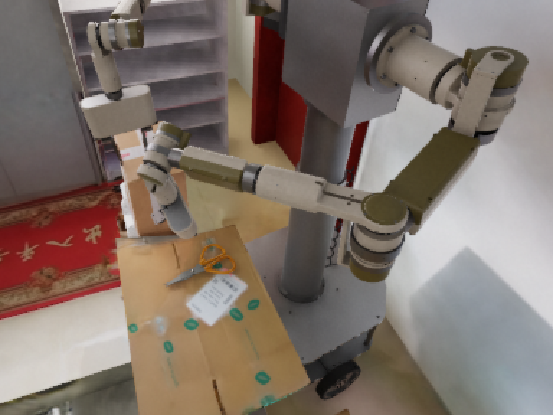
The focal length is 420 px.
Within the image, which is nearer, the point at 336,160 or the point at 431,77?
the point at 431,77

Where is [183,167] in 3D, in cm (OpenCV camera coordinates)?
(-14.9, -6.3, 66.1)

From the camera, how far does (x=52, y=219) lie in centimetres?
232.4

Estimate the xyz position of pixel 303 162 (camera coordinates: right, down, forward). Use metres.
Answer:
(0.077, -0.132, 1.232)

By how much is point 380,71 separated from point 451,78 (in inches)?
5.84

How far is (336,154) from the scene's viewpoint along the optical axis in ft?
3.835

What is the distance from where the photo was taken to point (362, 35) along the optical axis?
33.62 inches

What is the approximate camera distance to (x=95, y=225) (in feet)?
7.605

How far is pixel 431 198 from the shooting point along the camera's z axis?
65.8cm

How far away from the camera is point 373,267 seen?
2.098 ft

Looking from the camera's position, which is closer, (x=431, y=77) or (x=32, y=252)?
(x=431, y=77)

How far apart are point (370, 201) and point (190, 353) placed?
1.729ft

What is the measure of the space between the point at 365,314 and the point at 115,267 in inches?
50.33

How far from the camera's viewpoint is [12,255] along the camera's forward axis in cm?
211.9

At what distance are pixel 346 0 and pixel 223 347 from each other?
763 millimetres

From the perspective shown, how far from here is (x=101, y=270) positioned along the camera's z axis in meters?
2.100

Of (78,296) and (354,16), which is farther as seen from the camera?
(78,296)
